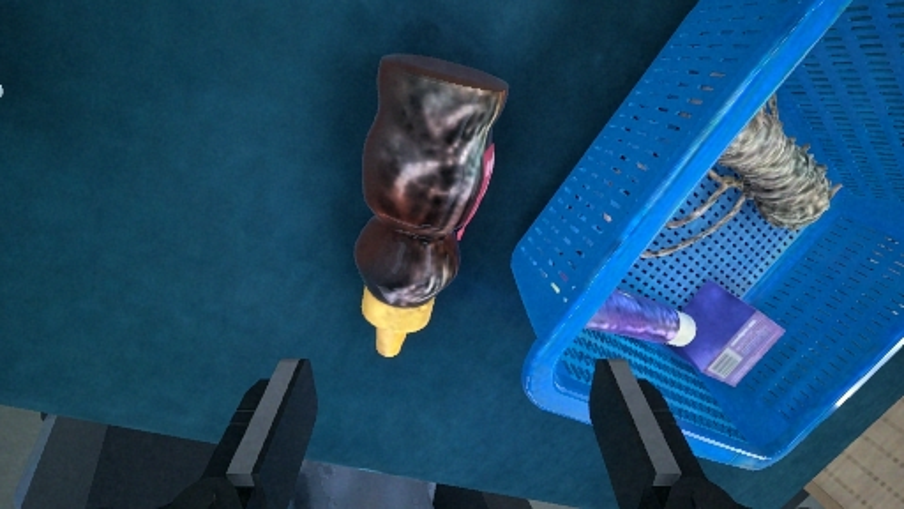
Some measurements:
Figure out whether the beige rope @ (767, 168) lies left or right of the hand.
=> I'd say right.
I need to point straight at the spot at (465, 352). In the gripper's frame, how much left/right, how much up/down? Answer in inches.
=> To line the gripper up with the spot at (465, 352) in its own frame, it should move 0.4 in right and 5.3 in down.
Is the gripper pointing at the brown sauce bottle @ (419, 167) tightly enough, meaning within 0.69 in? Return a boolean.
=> false
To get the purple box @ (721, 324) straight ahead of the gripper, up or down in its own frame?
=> In the end effector's frame, the vertical direction toward the purple box @ (721, 324) is down.
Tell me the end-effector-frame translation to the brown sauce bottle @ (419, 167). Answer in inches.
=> Move the gripper 0.6 in left, 1.3 in up and 3.6 in forward.
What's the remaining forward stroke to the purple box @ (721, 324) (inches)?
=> Around 8.4 in to go.
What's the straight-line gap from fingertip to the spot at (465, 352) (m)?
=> Roughly 0.216 m.
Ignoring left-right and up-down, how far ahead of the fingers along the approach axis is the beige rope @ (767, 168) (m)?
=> About 0.202 m, forward only.
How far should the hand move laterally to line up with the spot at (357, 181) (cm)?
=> Roughly 5.1 cm left.
